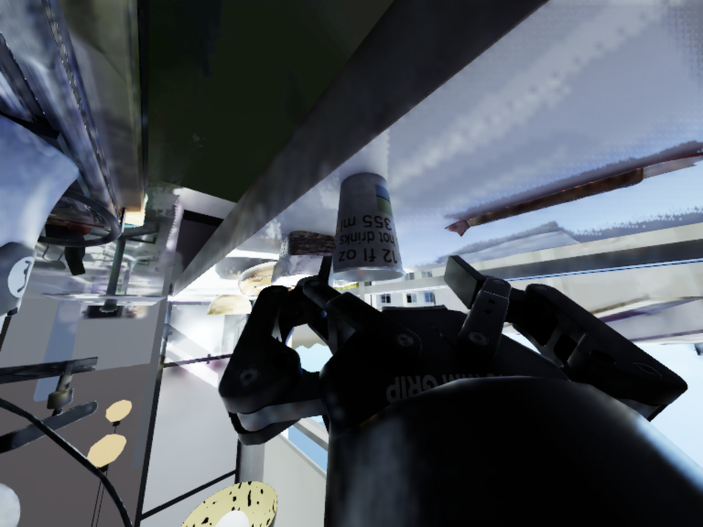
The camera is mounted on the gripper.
Between the spot at pixel (264, 436) and the coffee cup near (370, 201), which is at greater depth?
the coffee cup near (370, 201)
How far away from the viewer does the spot at pixel (447, 173) sit?
around 24.3cm
For the log: distance between the coffee cup near (370, 201) and the spot at pixel (420, 90)?
around 9.8cm
In terms of distance to the camera, which is greater: the spot at pixel (568, 364) or the spot at pixel (461, 168)?
the spot at pixel (461, 168)
